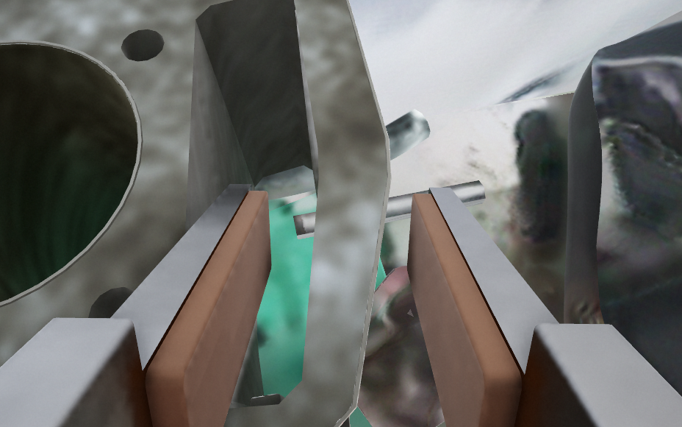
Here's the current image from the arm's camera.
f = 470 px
**Question:** which one closer to camera, point (112,267) or the grey curved bar near (400,135)?
**Answer:** point (112,267)

**Question:** depth from camera for point (477,241)
Give it in inches.
**Answer:** 2.4 inches

**Question:** Of point (300,162) and point (226,0), which has the smaller depth?
**Answer:** point (226,0)

**Question:** how about point (20,218), is it farther than 9.2 inches from the camera
(yes/no)
**Answer:** no

**Question:** Which is closer to the camera if you compare point (99,9) and point (387,362)?
**Answer:** point (99,9)

**Question:** What is the true 3D distance from the grey curved bar near (400,135) to point (20,218) (inches)?
**Answer:** 5.2 inches

**Question:** Between point (99,9) and point (387,362), how far is it (inches)?
**Answer:** 4.7 inches

